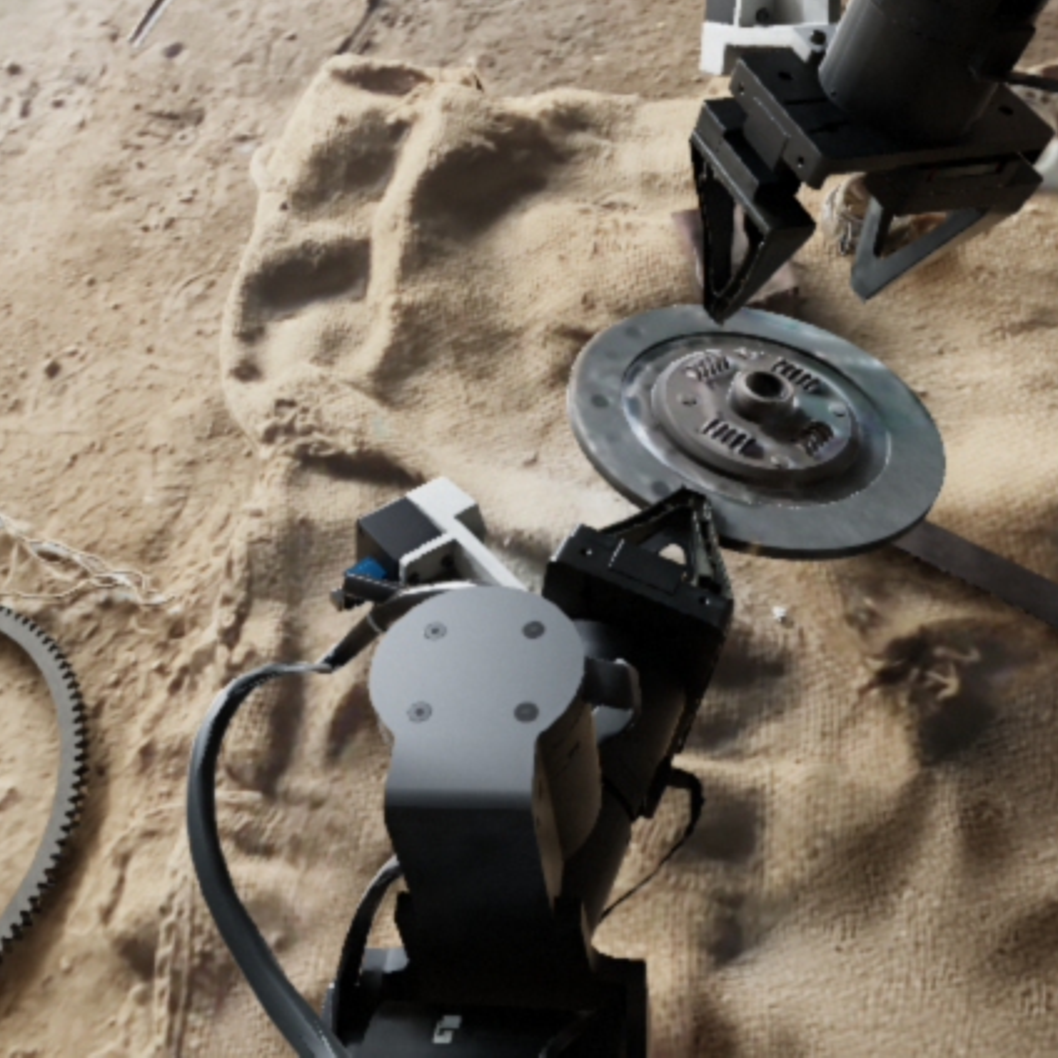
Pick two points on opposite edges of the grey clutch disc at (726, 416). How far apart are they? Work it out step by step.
Actual size ≈ 17.7 cm
Endpoints: (582, 349), (927, 511)
Apparent size = sqrt((927 - 582)^2 + (511 - 349)^2) = 381 px
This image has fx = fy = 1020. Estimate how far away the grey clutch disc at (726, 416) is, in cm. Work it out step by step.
Depth = focal length * actual size / apparent size = 1020 * 17.7 / 381 = 47.4 cm
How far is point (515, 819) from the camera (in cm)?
23.2
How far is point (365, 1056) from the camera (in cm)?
25.8
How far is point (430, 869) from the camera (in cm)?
24.9
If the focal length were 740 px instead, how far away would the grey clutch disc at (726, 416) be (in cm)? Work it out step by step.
Depth = focal length * actual size / apparent size = 740 * 17.7 / 381 = 34.4 cm
